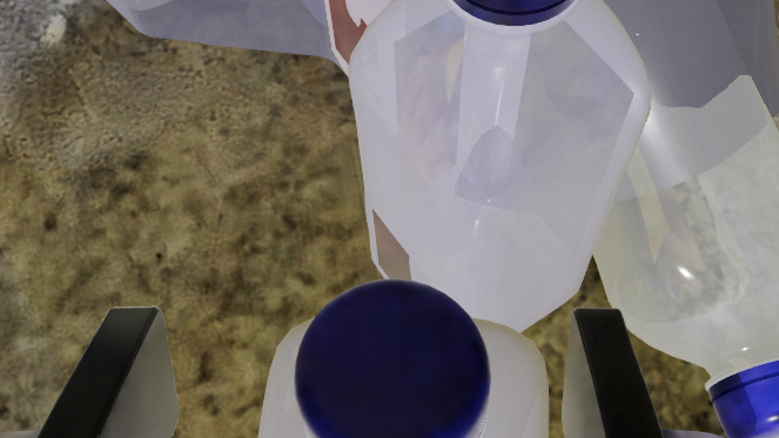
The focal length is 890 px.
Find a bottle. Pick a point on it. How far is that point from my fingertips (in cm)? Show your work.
Where the fingertips would meet: pixel (366, 343), depth: about 14.1 cm
Bottle: pixel (490, 182), depth: about 20.1 cm
Forward = object depth - fingertip depth = 20.1 - 14.1 = 6.0 cm
Right of the fingertips: about 2.5 cm
Down from the fingertips: about -3.2 cm
Straight-line distance = sqrt(forward^2 + right^2 + down^2) = sqrt(6.0^2 + 2.5^2 + (-3.2)^2) = 7.2 cm
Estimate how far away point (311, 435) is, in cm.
13.5
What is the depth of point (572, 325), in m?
0.130
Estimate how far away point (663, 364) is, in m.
0.321
